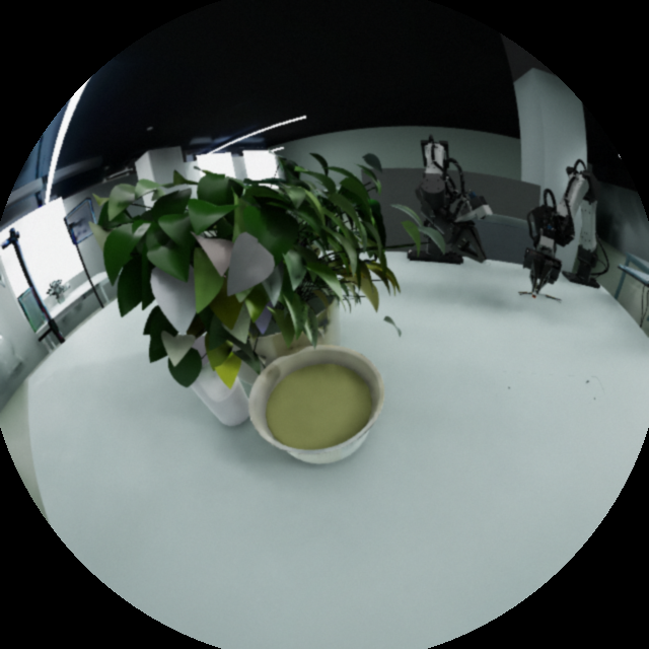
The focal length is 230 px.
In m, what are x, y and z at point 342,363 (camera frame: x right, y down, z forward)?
(0.025, 0.056, 0.330)

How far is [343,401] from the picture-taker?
0.899 ft

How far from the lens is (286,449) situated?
0.208m

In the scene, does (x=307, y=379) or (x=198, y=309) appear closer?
(x=198, y=309)

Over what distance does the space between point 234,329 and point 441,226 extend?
50.3 centimetres

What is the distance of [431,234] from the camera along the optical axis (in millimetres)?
205

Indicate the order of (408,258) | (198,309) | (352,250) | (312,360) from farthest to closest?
1. (408,258)
2. (312,360)
3. (352,250)
4. (198,309)

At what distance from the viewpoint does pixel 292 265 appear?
0.608 feet

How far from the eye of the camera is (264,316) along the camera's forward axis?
252mm

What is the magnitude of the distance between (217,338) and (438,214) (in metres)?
0.530

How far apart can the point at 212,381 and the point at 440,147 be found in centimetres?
82.4

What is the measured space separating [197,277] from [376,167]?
236 millimetres

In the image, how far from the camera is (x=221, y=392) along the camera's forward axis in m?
0.274

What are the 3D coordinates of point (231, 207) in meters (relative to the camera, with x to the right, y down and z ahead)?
(-0.077, -0.097, 0.168)

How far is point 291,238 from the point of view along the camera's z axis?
18.0 cm

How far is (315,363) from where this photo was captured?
341 millimetres

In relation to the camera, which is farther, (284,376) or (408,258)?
(408,258)
